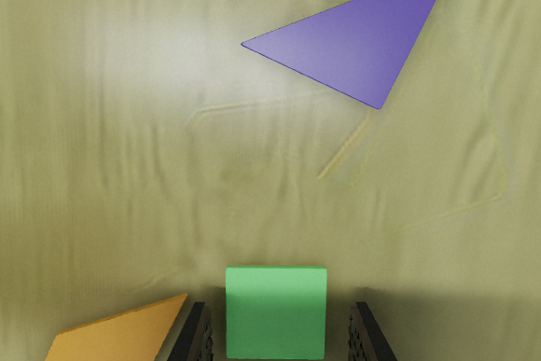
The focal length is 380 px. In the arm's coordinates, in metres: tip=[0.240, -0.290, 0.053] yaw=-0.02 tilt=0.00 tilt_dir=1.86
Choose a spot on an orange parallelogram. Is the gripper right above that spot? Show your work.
Orange parallelogram: pixel (100, 355)
Spot straight below the gripper: (280, 314)
Offset right in the picture ≈ -0.078 m
Offset up in the picture ≈ -0.020 m
Picture right, in the arm's axes = (cos(yaw), sin(yaw)) = (cos(-0.02), sin(-0.02)) = (1.000, -0.020)
Picture up, in the arm's axes = (-sin(yaw), cos(yaw)) = (0.020, 1.000)
Move = offset right × picture right + offset up × picture up = -0.078 × (1.000, -0.020) + (-0.020) × (0.020, 1.000) = (-0.078, -0.018) m
Goal = tip + move = (0.240, -0.290) + (-0.078, -0.018) = (0.162, -0.308) m
Distance to move = √((-0.078)² + (-0.018)²) = 0.080 m
Lined up (within 0.02 m)? 0.080 ≥ 0.02, so no
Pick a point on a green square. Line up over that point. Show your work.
Green square: pixel (270, 294)
Spot straight below the gripper: (280, 314)
Offset right in the picture ≈ -0.004 m
Offset up in the picture ≈ 0.010 m
Picture right, in the arm's axes = (cos(yaw), sin(yaw)) = (cos(-0.02), sin(-0.02)) = (1.000, -0.020)
Picture up, in the arm's axes = (-sin(yaw), cos(yaw)) = (0.020, 1.000)
Move = offset right × picture right + offset up × picture up = -0.004 × (1.000, -0.020) + 0.010 × (0.020, 1.000) = (-0.004, 0.010) m
Goal = tip + move = (0.240, -0.290) + (-0.004, 0.010) = (0.236, -0.280) m
Distance to move = √((-0.004)² + 0.010²) = 0.011 m
Lined up already (within 0.02 m)? 0.011 < 0.02, so yes
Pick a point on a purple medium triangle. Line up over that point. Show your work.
Purple medium triangle: pixel (367, 42)
Spot straight below the gripper: (280, 314)
Offset right in the picture ≈ 0.032 m
Offset up in the picture ≈ 0.111 m
Picture right, in the arm's axes = (cos(yaw), sin(yaw)) = (cos(-0.02), sin(-0.02)) = (1.000, -0.020)
Picture up, in the arm's axes = (-sin(yaw), cos(yaw)) = (0.020, 1.000)
Move = offset right × picture right + offset up × picture up = 0.032 × (1.000, -0.020) + 0.111 × (0.020, 1.000) = (0.034, 0.110) m
Goal = tip + move = (0.240, -0.290) + (0.034, 0.110) = (0.274, -0.180) m
Distance to move = √(0.034² + 0.110²) = 0.115 m
Lined up already (within 0.02 m)? 0.115 ≥ 0.02, so no
